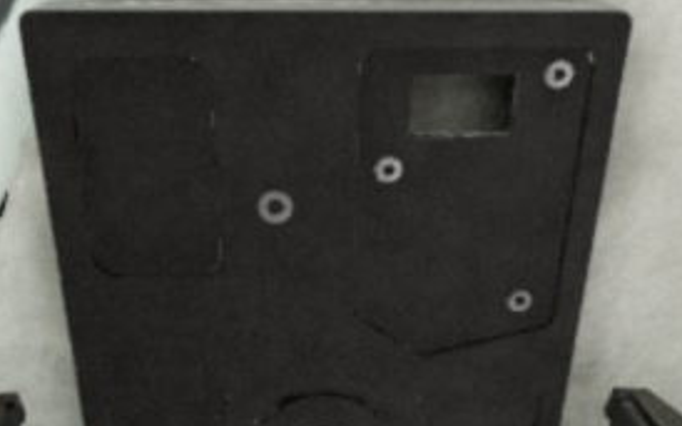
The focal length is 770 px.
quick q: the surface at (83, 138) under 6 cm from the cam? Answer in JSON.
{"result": false}

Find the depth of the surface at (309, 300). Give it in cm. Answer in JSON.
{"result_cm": 10.2}

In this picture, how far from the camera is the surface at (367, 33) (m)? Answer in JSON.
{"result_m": 0.090}

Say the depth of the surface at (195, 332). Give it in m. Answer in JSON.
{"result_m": 0.103}

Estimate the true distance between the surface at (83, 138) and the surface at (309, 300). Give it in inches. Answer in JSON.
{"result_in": 1.4}

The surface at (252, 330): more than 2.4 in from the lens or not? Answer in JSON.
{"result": true}

